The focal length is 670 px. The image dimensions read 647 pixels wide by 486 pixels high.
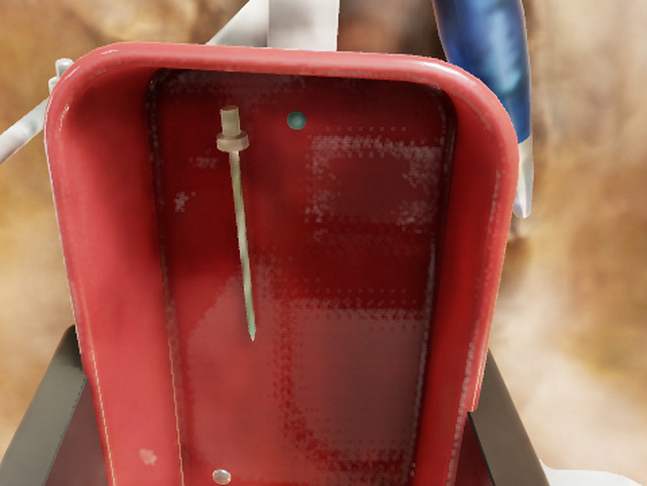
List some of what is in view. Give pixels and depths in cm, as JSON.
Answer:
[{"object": "small beige rod", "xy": [228, 142], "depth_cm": 8.2}]

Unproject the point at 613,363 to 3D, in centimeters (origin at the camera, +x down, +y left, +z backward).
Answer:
(2.2, -5.3, -12.6)

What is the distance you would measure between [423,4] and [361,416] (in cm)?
6.4

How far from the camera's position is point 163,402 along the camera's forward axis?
0.105 metres

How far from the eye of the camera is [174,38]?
106 millimetres

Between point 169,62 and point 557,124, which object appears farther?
point 557,124

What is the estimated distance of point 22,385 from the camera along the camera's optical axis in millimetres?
130

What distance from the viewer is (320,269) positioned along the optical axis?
0.094 metres

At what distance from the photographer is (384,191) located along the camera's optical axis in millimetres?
87

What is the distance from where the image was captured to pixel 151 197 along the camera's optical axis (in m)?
0.090

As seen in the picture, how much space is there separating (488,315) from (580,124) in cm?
4.5

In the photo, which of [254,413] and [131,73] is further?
[254,413]

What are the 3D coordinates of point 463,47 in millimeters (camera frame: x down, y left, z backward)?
(-26, -19, -92)

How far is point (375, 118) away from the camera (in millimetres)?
83

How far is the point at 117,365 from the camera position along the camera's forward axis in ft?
0.290

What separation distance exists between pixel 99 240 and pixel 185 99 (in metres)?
0.021

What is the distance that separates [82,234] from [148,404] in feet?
0.114
